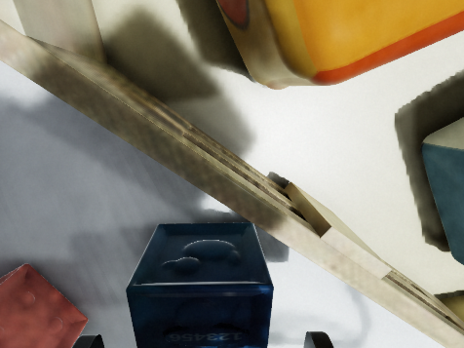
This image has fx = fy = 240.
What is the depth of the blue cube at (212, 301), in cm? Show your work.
Physical size ≈ 5.3 cm
Edge pixels: (128, 303), (272, 301)
Size in pixels = √((272 − 128)² + (303 − 301)²) = 144 px
Depth = focal length × physical size / size in pixels = 240 × 5.3 / 144 = 8.8 cm
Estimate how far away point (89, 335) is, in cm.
8.5
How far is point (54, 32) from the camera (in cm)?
6.9
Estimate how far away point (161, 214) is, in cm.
13.4
